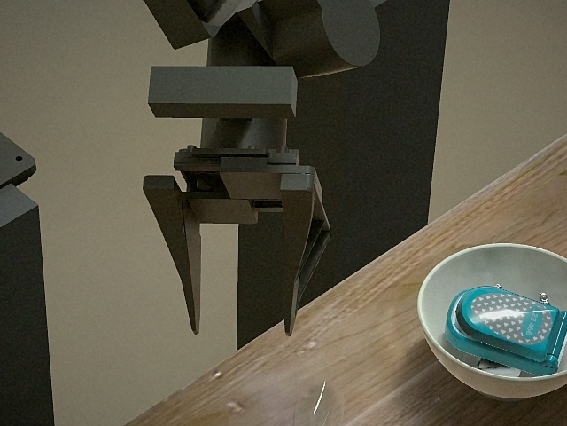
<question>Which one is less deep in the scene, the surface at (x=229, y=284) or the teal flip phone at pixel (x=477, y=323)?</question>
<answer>teal flip phone at pixel (x=477, y=323)</answer>
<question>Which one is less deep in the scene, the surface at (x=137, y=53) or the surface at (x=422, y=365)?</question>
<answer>surface at (x=422, y=365)</answer>
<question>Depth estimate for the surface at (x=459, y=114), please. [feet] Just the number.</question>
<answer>10.3</answer>
